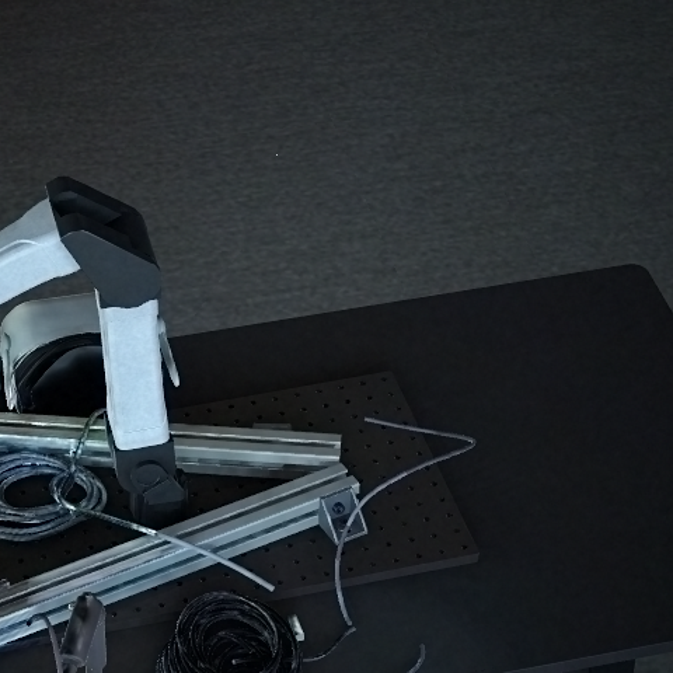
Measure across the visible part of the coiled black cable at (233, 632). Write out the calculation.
Actual size ≈ 11.9 cm
Endpoints: (175, 632), (293, 632)
Apparent size = 293 - 175 = 118 px
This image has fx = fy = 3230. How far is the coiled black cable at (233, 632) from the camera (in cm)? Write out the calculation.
Depth = focal length · actual size / apparent size = 3230 · 11.9 / 118 = 325.7 cm
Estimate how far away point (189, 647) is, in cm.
325.7
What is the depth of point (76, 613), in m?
3.000
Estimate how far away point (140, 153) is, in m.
5.166
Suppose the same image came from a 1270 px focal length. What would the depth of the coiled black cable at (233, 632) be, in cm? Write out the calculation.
Depth = focal length · actual size / apparent size = 1270 · 11.9 / 118 = 128.1 cm
